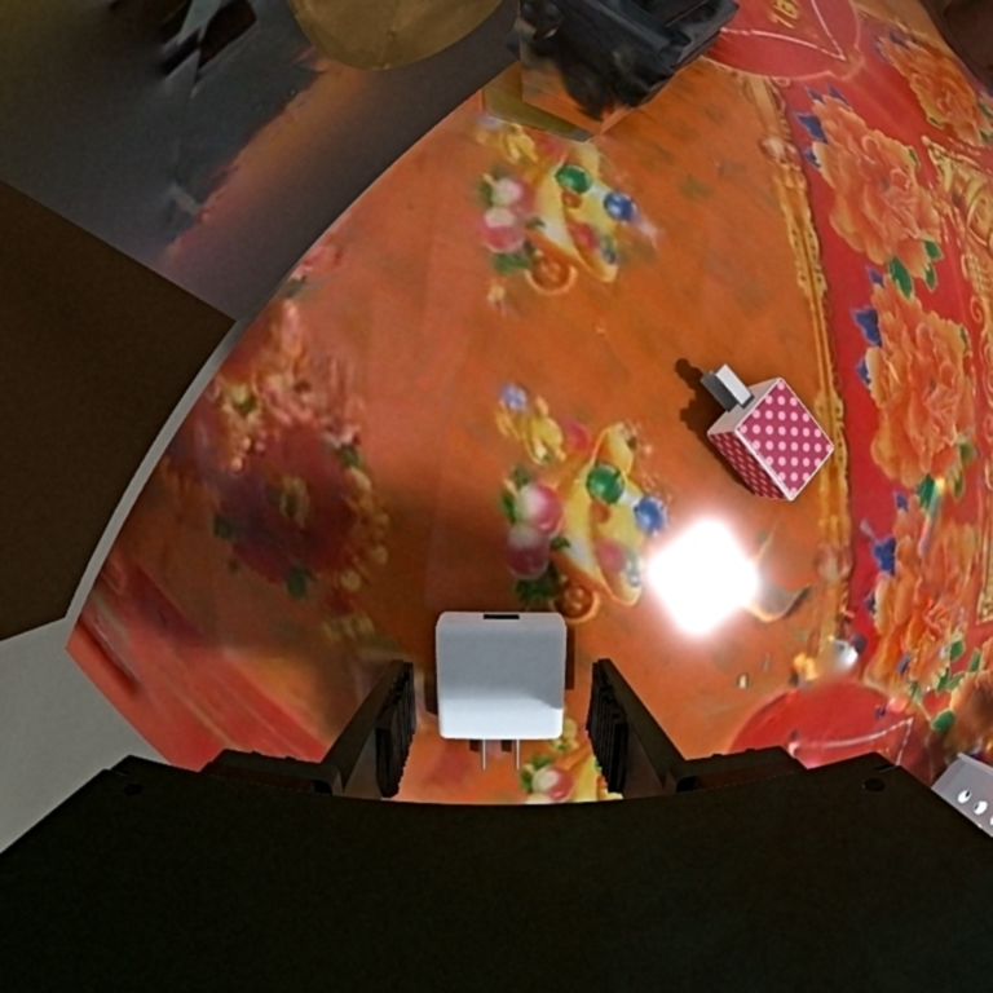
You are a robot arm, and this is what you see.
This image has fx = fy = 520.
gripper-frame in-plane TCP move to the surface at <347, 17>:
11.2 cm left, then 41.3 cm up
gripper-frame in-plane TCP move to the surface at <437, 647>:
2.1 cm left, then 1.5 cm up
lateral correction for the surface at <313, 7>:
12.7 cm left
